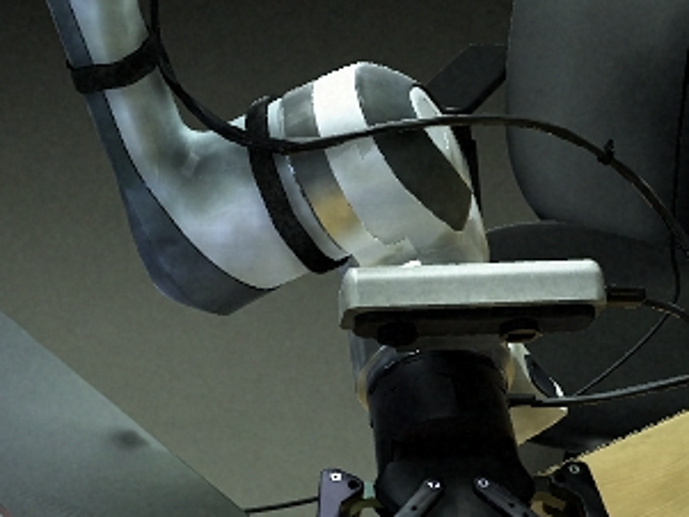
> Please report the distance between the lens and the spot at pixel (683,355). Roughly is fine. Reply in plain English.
About 2.0 m from the camera.
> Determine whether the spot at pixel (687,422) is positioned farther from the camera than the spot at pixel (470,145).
No
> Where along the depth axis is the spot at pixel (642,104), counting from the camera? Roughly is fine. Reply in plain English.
I'd say 2.2 m.
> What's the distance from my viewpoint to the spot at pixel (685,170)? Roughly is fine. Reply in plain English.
Close to 2.2 m.
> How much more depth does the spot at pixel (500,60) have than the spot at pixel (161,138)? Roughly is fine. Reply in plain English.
The spot at pixel (500,60) is farther by 1.4 m.
